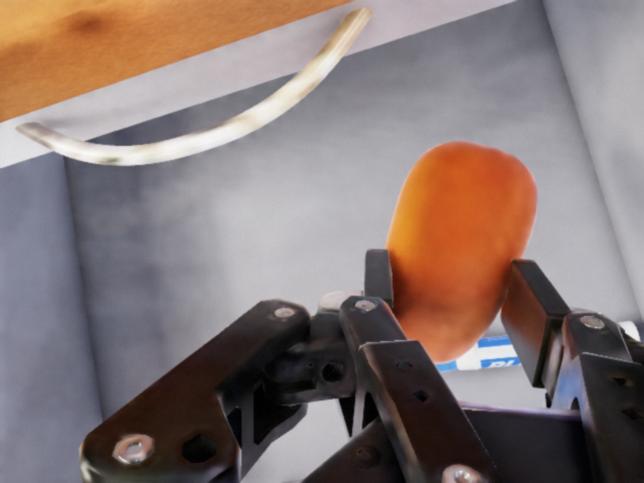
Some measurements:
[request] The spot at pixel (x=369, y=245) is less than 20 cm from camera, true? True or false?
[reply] False
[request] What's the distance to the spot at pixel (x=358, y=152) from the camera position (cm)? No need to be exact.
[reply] Approximately 34 cm
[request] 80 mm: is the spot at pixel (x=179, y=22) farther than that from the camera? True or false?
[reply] True
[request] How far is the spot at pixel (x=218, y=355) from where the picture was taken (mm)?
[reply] Approximately 104 mm
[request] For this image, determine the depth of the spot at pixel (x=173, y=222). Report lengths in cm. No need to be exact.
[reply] Approximately 36 cm
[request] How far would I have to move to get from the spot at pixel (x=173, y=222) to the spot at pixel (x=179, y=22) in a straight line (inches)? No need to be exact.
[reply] Approximately 9 in
